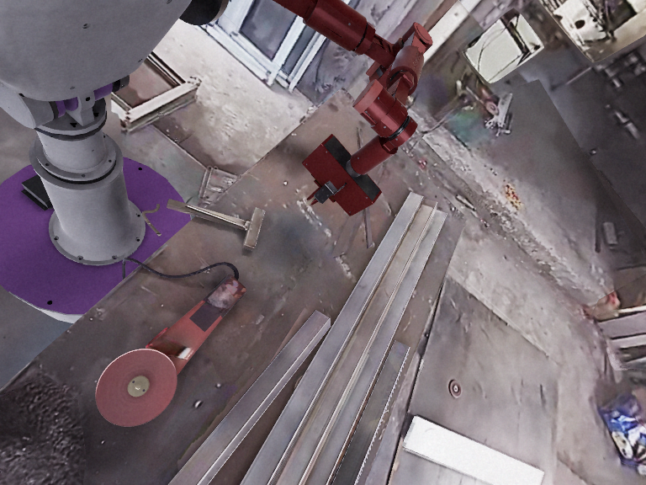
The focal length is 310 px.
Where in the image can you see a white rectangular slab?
(464, 460)

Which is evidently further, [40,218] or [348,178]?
[40,218]

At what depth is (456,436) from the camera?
1.73 meters

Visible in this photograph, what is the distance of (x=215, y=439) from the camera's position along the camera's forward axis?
55.7 centimetres

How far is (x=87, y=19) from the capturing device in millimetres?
283

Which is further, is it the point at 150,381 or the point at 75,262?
the point at 75,262

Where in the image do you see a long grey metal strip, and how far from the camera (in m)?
[243, 420], 0.578 m

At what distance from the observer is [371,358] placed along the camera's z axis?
758 mm

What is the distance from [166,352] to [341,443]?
15.65 inches

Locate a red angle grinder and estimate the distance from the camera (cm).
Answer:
(154, 382), 48.9 cm

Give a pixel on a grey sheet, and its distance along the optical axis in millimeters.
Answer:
[463, 340], 2030 millimeters

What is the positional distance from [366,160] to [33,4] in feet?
1.51

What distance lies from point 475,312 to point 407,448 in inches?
40.17

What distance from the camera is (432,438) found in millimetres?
1652

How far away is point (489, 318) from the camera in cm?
222.2

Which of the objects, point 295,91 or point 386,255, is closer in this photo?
point 386,255

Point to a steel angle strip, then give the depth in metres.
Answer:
[319, 470], 0.619 metres

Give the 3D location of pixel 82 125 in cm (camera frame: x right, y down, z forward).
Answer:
(-40.8, -19.8, 53.4)

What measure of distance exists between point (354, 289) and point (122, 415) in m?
0.53

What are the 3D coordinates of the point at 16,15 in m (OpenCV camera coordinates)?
(-0.234, -0.173, 0.240)

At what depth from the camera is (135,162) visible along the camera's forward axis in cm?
113.6

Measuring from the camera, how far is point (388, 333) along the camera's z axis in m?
0.80
